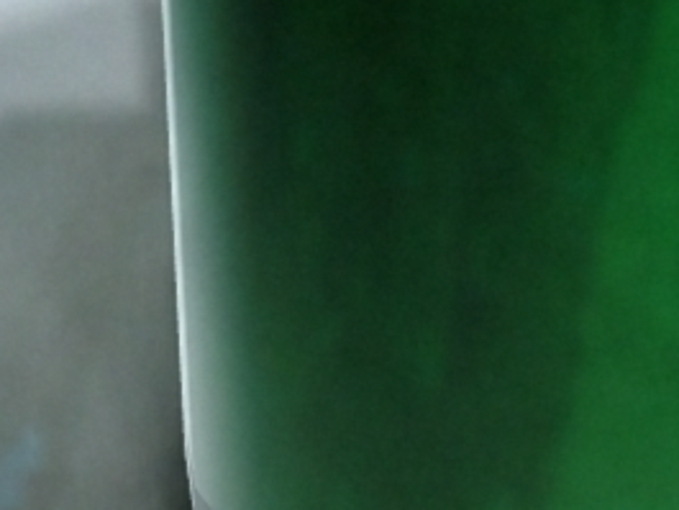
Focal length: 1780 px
Please identify which of the surface at [16, 288] and the surface at [631, 16] is nearest the camera. Reply in plain English.
Answer:
The surface at [631, 16], by the look of it.
Estimate the true distance between the surface at [393, 411] and the surface at [172, 37]. Report lengths in centimetres. Reply in plain English.
Answer:
I get 3.1 cm.
i need the depth for the surface at [518, 242]
Report lengths in centimetres. Reply in plain English.
Answer:
Depth: 11.6 cm.
Compute the depth of the surface at [316, 237] in camera coordinates. Report lengths in centimetres. Reply in plain English.
Answer:
Approximately 12.3 cm.
How far is the surface at [16, 288] away from the surface at [631, 16]? Report lengths in centimetres. Reply in plain English.
Answer:
They're about 10.2 cm apart.
How far off is the surface at [172, 37] from whoever took this picture? Report lengths in centimetres. Reply in plain English.
Answer:
12.9 cm, roughly.
How far is the surface at [393, 411] from where the picture was taken? Report lengths in centimetres. Reply in plain English.
Answer:
It's about 12.7 cm away.
